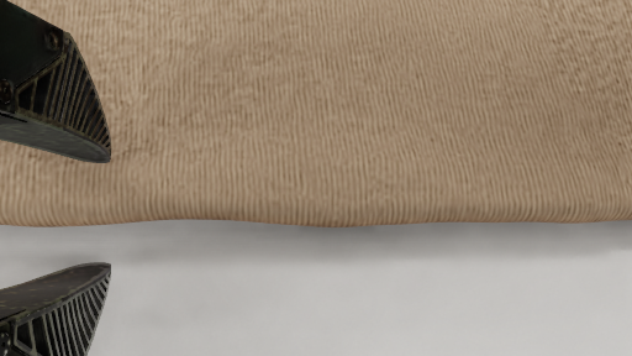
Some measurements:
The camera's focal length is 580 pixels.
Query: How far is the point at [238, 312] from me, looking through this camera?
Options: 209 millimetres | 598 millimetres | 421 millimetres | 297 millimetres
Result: 209 millimetres
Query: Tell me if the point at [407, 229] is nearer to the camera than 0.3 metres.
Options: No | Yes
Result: Yes
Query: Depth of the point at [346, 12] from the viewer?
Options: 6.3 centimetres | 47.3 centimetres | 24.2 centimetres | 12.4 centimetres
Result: 24.2 centimetres
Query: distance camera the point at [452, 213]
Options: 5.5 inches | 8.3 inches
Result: 8.3 inches
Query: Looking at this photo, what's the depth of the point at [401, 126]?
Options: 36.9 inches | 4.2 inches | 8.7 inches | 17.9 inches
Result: 8.7 inches
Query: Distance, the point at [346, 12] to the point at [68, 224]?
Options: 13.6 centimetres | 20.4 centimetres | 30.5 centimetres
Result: 13.6 centimetres
